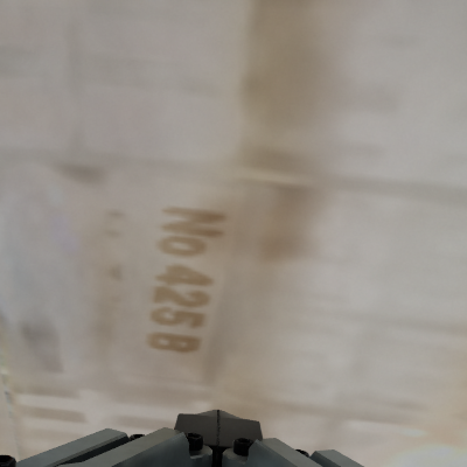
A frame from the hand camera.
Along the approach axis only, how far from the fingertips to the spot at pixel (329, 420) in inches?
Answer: 0.5 in
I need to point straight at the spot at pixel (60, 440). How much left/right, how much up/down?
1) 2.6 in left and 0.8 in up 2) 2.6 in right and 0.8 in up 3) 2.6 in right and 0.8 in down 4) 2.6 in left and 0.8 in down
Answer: 4
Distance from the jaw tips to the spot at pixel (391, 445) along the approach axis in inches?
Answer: 0.7 in
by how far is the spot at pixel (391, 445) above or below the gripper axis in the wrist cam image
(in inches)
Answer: 0.6 in down
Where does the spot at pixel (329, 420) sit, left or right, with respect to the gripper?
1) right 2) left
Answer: 1
